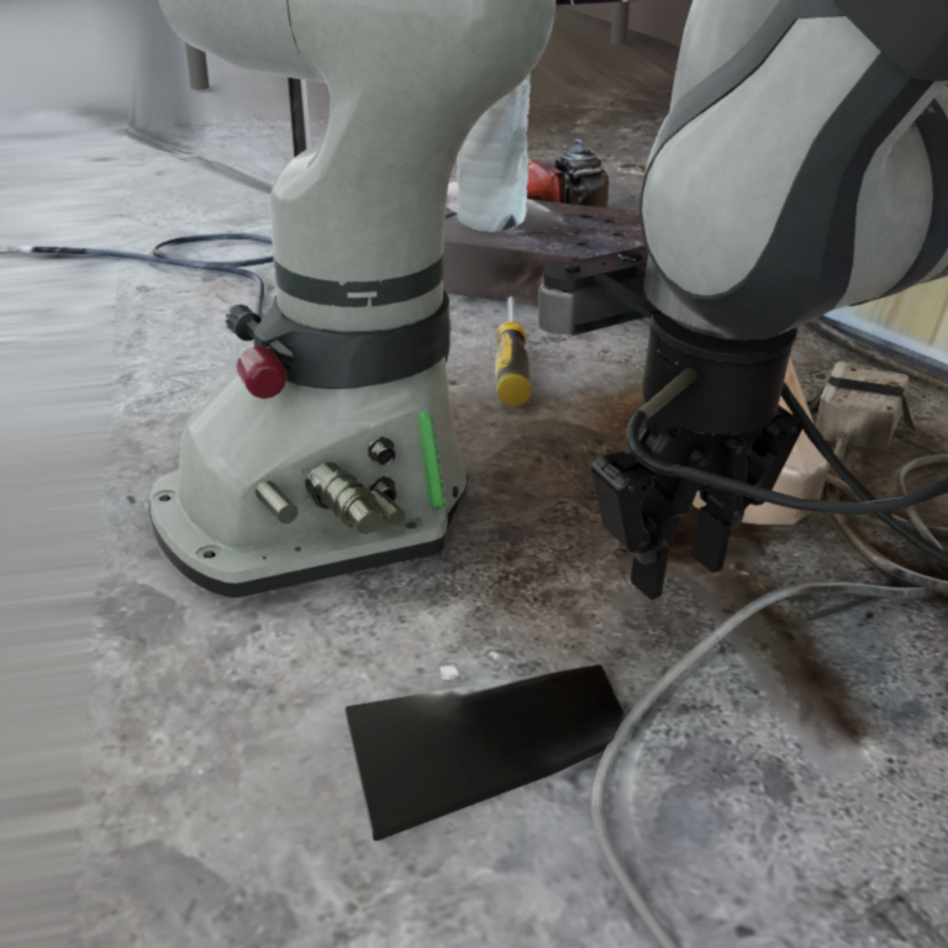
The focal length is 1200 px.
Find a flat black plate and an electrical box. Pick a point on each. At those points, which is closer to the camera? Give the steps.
Flat black plate: pixel (499, 731), depth ≈ 66.9 cm
Electrical box: pixel (873, 409), depth ≈ 93.6 cm
Comparison: 66.9 < 93.6
Closer: flat black plate
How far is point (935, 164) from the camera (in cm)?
45.5
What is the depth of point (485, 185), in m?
1.182
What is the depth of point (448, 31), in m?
0.622
